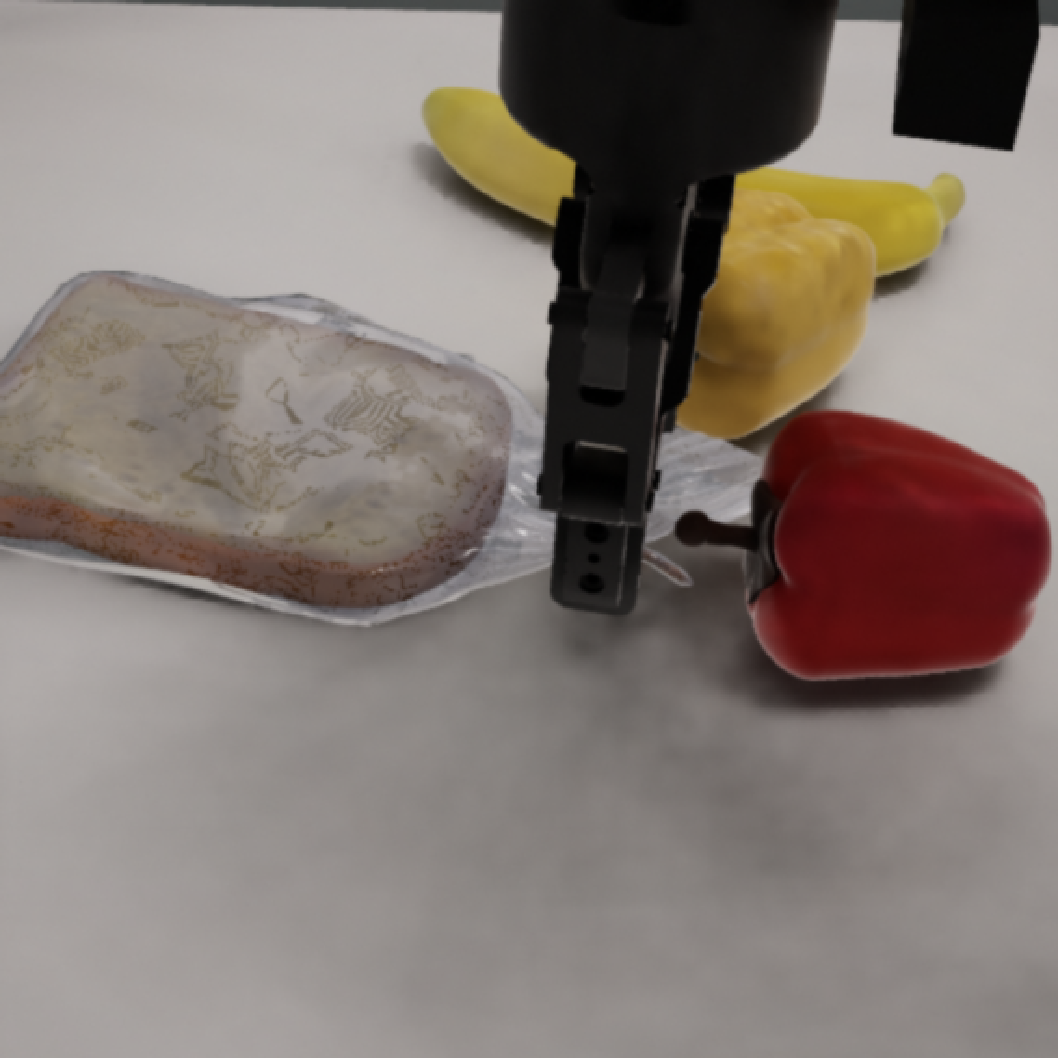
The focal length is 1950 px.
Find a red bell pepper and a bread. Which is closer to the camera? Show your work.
Red bell pepper: at (833, 573), depth: about 47.5 cm
Bread: at (339, 411), depth: about 55.2 cm
Compare the depths: 47.5 < 55.2
Closer: red bell pepper
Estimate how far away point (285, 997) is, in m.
0.415
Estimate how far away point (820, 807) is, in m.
0.473
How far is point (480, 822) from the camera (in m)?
0.460
